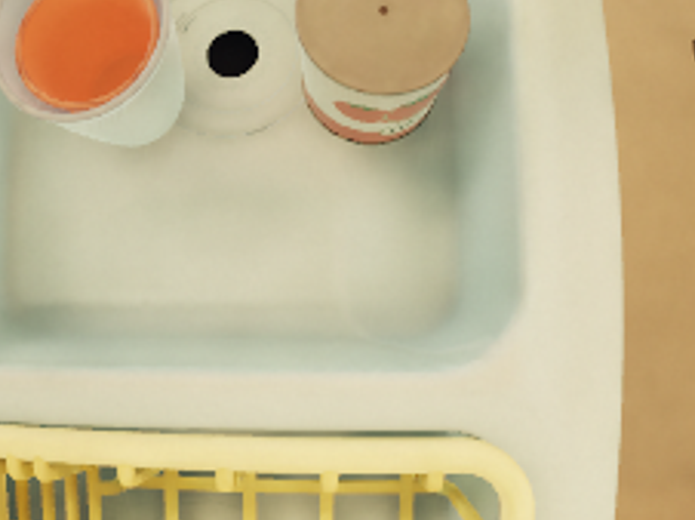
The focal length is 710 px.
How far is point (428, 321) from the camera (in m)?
0.225
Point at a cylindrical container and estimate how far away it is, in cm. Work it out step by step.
Location: (404, 50)
Edges: (299, 40), (466, 40)
Size in pixels = 466 - 299 = 167 px
Physical size ~ 4.3 cm
Depth = focal length * physical size / size in pixels = 710 * 4.3 / 167 = 18.3 cm
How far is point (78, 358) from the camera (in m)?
0.186
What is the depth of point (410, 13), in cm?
17.3
